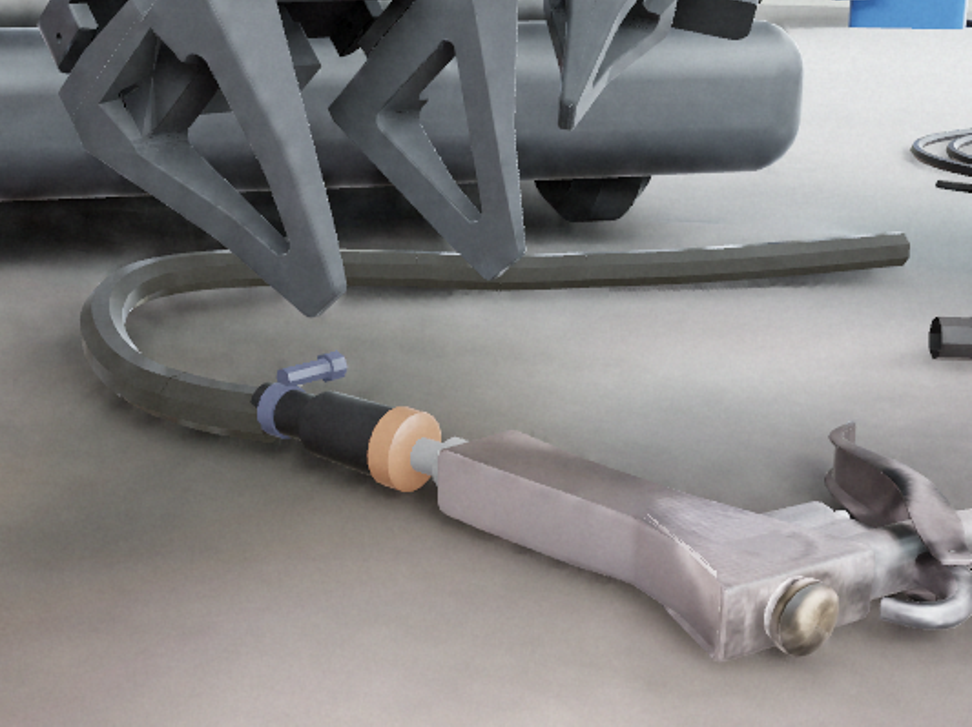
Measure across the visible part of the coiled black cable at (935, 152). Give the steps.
Real size ≈ 3.1 cm
Edges: (912, 152), (962, 152)
Size in the image = 962 − 912 = 50 px
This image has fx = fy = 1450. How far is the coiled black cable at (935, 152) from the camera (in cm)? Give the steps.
Depth = focal length × real size / size in the image = 1450 × 3.1 / 50 = 89.9 cm
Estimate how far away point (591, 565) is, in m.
0.320
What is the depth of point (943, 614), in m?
0.282
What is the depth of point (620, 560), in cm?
31.4
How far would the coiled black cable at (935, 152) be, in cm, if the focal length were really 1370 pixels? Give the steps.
Depth = focal length × real size / size in the image = 1370 × 3.1 / 50 = 84.9 cm
